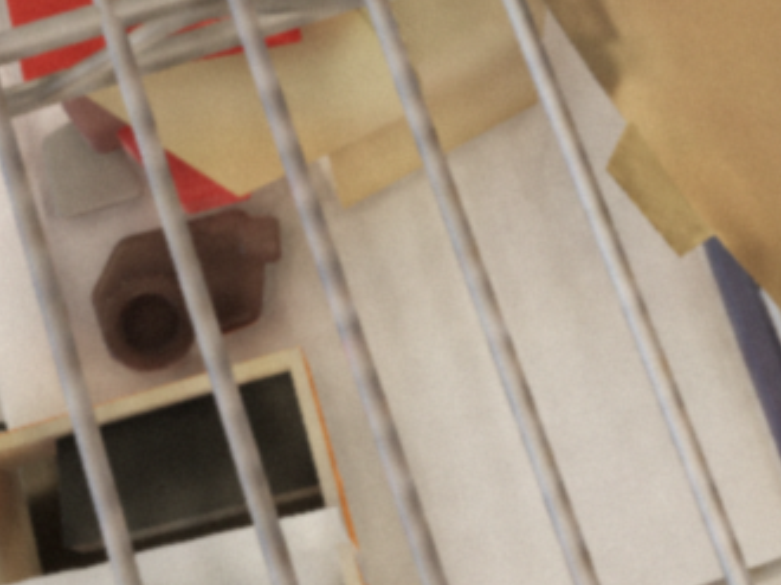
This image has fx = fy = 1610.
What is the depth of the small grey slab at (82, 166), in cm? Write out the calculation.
True size ≈ 3.4 cm
Endpoints: (47, 176), (127, 154)
Size in the image = √((127 − 47)² + (176 − 154)²) = 83 px
Distance from the camera = focal length × true size ÷ size in the image = 1610 × 3.4 ÷ 83 = 66.0 cm
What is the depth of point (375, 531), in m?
0.636
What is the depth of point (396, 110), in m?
0.568
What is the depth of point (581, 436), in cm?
64.8
